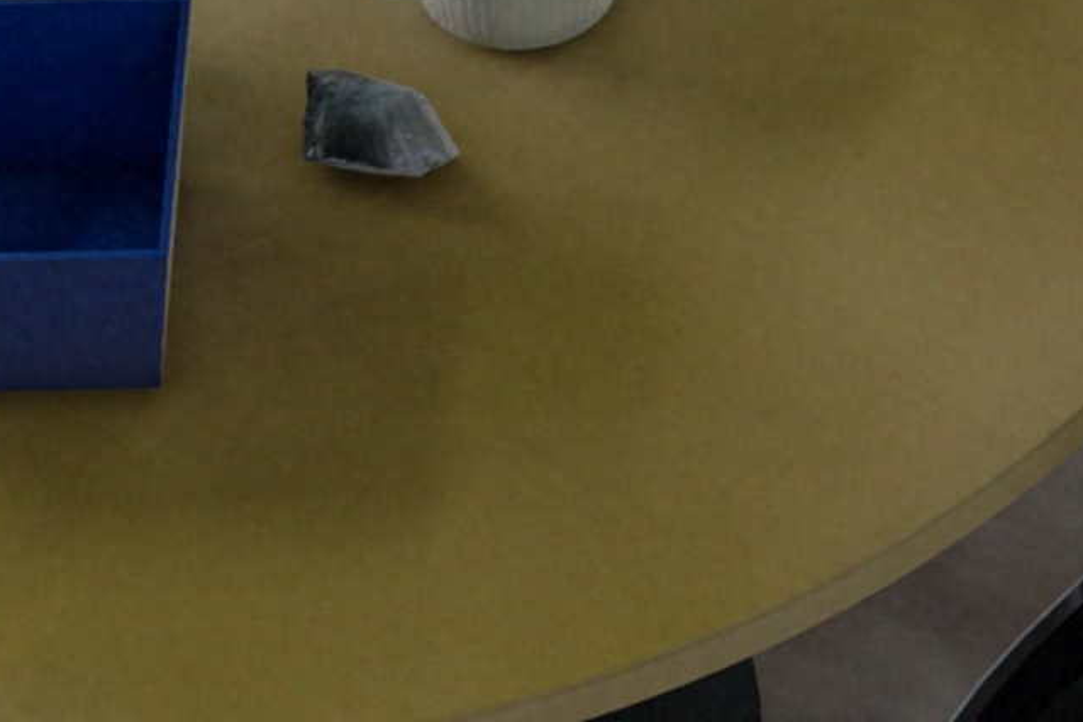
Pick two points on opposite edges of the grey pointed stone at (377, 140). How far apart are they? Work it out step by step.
Actual size: about 3.6 cm
Edges: (371, 173), (388, 83)
Apparent size = sqrt((388 - 371)^2 + (173 - 83)^2) = 92 px
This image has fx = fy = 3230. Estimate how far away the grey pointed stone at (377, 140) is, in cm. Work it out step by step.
Distance from the camera = focal length * actual size / apparent size = 3230 * 3.6 / 92 = 126.4 cm
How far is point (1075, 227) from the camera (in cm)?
121.5
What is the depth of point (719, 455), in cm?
114.1
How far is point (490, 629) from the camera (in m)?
1.090
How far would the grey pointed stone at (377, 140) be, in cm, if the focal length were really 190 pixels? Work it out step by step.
Distance from the camera = focal length * actual size / apparent size = 190 * 3.6 / 92 = 7.4 cm
